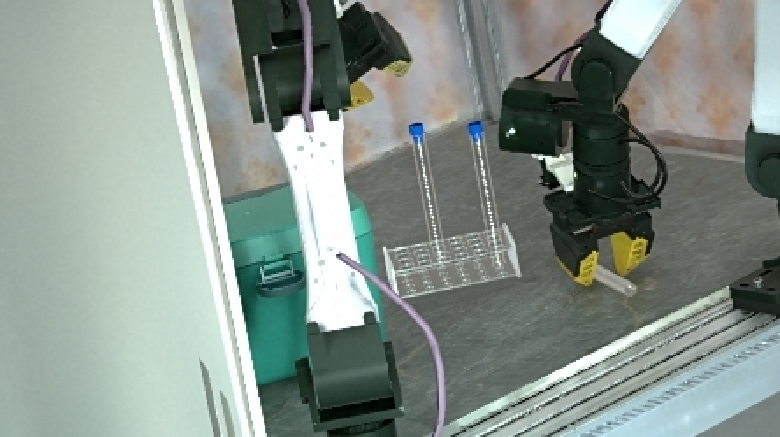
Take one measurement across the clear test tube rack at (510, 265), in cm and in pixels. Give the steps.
Physical size ≈ 13.3 cm
Opposite edges: (388, 273), (516, 249)
Apparent size = √((516 - 388)² + (273 - 249)²) = 130 px
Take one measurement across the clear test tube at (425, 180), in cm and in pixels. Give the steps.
Physical size ≈ 11.8 cm
Opposite edges: (417, 135), (437, 243)
Apparent size = √((437 - 417)² + (243 - 135)²) = 110 px
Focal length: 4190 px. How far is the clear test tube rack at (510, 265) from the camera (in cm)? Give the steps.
Distance from the camera = focal length × physical size / apparent size = 4190 × 13.3 / 130 = 428.7 cm
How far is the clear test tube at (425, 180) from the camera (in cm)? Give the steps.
Distance from the camera = focal length × physical size / apparent size = 4190 × 11.8 / 110 = 449.5 cm
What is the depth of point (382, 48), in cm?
410.0
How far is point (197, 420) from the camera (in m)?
3.31
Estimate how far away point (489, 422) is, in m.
3.93
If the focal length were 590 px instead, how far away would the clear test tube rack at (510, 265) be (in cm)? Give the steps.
Distance from the camera = focal length × physical size / apparent size = 590 × 13.3 / 130 = 60.4 cm
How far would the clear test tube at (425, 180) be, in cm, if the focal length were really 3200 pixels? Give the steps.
Distance from the camera = focal length × physical size / apparent size = 3200 × 11.8 / 110 = 343.3 cm
